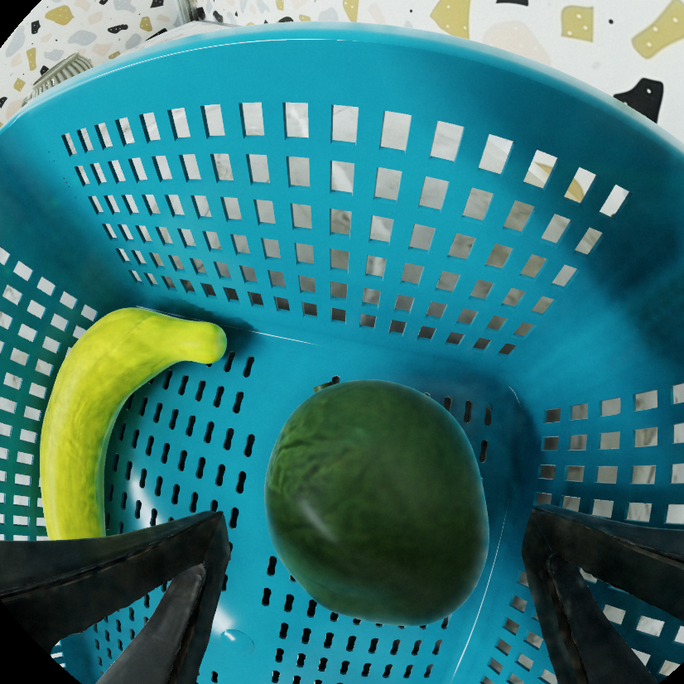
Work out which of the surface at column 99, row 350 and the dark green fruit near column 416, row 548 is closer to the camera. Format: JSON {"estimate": "dark green fruit near column 416, row 548"}
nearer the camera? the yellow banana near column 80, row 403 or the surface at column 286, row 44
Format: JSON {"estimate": "surface at column 286, row 44"}
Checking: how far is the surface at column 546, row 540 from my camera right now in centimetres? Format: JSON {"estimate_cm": 5.3}
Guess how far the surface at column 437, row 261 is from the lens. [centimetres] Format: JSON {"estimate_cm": 8.0}
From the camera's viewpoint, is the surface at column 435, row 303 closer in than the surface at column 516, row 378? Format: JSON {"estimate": false}
